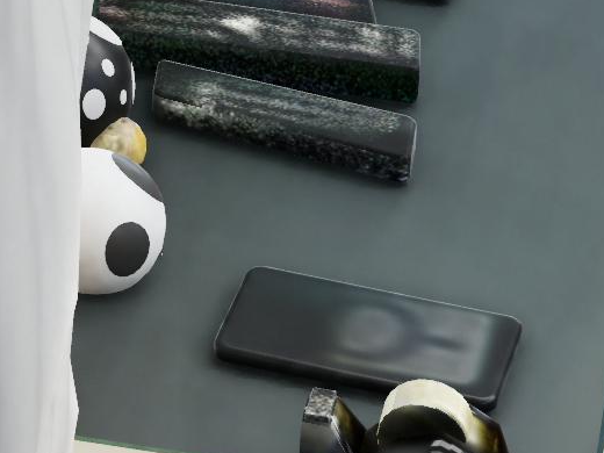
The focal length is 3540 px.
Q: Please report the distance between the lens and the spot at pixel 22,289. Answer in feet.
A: 3.0 ft
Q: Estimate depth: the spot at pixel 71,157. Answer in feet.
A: 3.0 ft
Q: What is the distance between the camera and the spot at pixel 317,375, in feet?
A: 6.1 ft
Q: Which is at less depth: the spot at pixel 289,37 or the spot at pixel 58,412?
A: The spot at pixel 58,412
